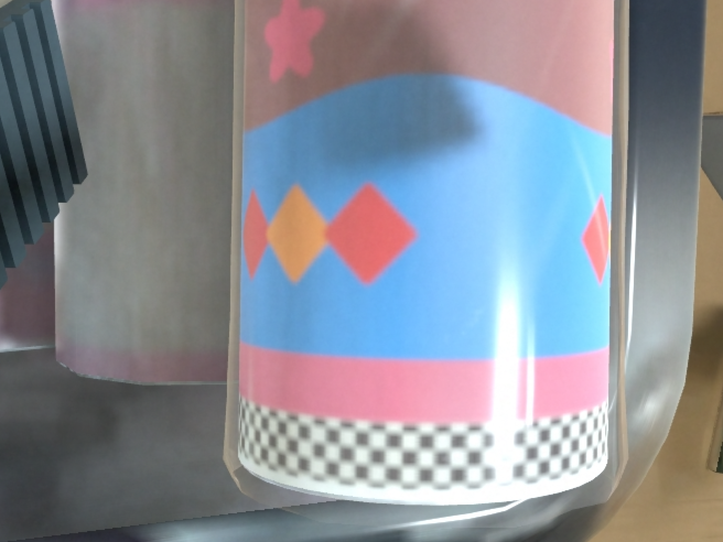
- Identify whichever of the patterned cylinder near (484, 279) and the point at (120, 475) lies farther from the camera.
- The point at (120, 475).
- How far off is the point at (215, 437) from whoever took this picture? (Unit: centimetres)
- Approximately 20 centimetres.
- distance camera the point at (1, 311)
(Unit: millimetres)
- Approximately 212 millimetres.
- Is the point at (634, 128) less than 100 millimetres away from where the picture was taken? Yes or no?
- No.
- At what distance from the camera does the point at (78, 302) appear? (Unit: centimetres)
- Approximately 19 centimetres.
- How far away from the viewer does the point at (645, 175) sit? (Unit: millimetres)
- Approximately 178 millimetres.
